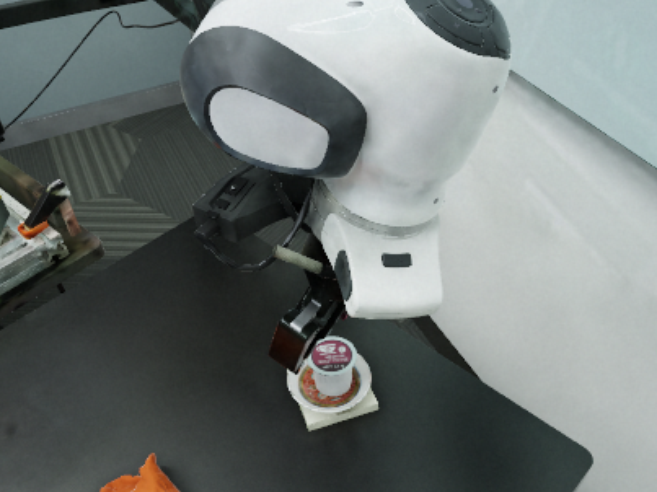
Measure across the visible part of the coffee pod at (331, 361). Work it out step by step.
Real size ≈ 5.9 cm
Edges: (331, 337), (331, 395)
Apparent size = 395 - 337 = 58 px
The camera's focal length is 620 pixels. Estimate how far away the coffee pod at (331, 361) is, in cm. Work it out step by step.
Distance = focal length · real size / apparent size = 620 · 5.9 / 58 = 63.1 cm
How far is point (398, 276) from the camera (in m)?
0.40
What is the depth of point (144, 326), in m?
0.74
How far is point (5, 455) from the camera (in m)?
0.63
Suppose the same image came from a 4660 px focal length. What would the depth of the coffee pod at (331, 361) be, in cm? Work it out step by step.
Distance = focal length · real size / apparent size = 4660 · 5.9 / 58 = 474.0 cm
